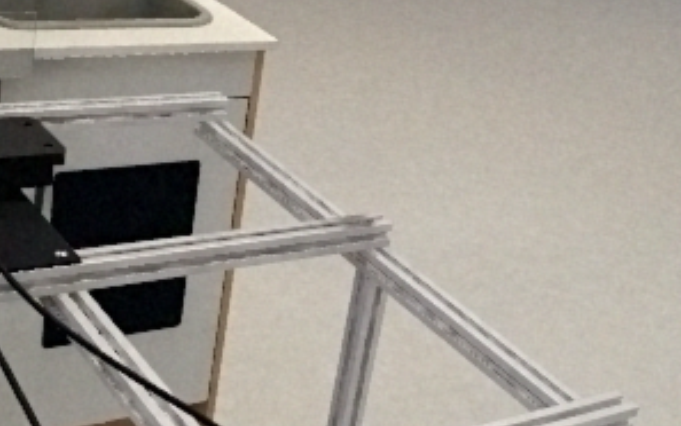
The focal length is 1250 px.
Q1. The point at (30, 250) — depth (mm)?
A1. approx. 789 mm

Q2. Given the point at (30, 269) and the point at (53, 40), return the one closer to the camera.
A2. the point at (30, 269)

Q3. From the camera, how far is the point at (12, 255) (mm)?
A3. approx. 780 mm

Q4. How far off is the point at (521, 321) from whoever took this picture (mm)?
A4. approx. 2279 mm

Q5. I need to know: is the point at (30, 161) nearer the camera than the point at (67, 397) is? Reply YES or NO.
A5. YES

